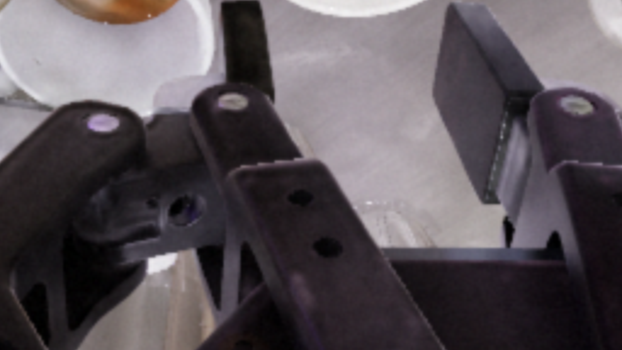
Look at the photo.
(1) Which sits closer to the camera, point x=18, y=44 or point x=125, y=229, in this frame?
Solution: Point x=125, y=229
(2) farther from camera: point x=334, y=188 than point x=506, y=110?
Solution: No
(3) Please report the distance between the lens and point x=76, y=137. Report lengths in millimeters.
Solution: 113 mm
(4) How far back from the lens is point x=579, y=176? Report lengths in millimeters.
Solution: 108 mm
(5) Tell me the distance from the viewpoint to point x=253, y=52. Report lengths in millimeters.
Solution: 144 mm
